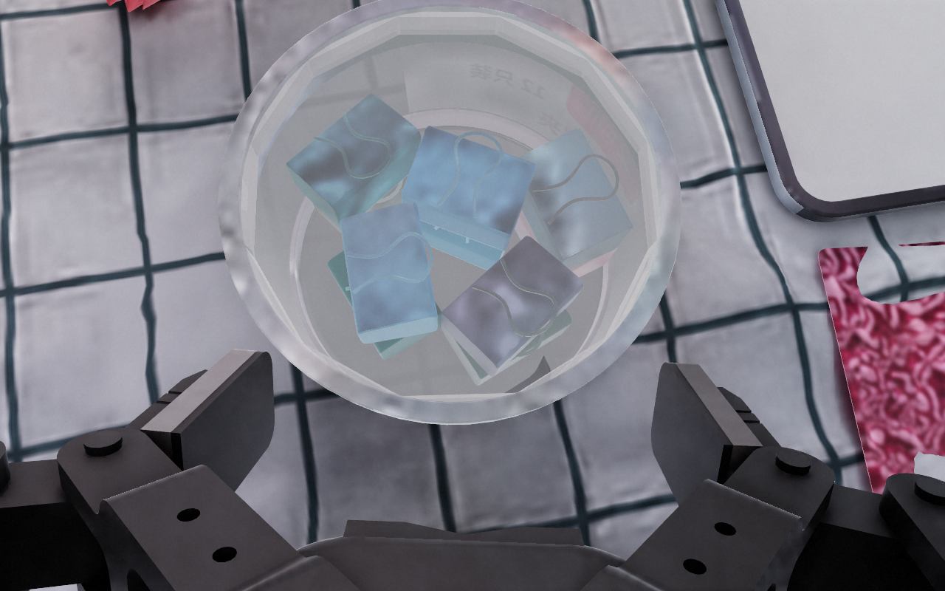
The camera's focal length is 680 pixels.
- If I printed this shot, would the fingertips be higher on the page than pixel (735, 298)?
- no
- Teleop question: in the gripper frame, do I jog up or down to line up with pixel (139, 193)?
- up
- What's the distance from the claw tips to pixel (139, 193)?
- 12.6 cm
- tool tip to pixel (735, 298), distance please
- 10.0 cm
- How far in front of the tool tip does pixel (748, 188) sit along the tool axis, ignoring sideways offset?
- 7.8 cm
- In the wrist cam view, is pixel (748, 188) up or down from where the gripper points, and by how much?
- up: 3.1 cm
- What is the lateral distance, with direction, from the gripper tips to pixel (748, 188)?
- right: 9.2 cm
